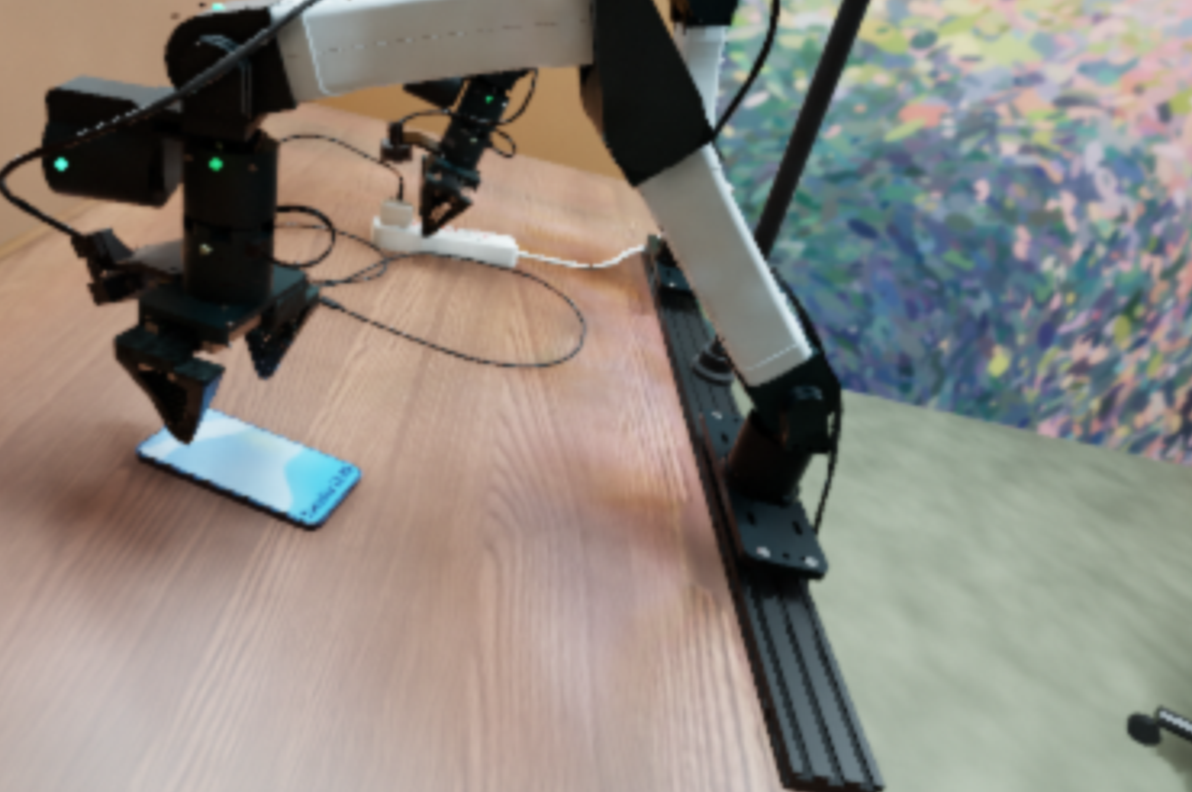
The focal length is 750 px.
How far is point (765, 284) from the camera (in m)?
0.54
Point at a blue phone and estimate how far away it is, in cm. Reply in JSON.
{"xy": [243, 458], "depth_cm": 58.8}
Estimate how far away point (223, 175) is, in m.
0.46
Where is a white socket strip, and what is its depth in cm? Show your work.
Location: (459, 243)
Opposite edges: (370, 232), (518, 252)
Apparent size = √((518 - 370)² + (252 - 232)²) = 149 px
Actual size ≈ 20.3 cm
Depth = focal length × actual size / apparent size = 750 × 20.3 / 149 = 102.2 cm
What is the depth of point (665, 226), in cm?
51.0
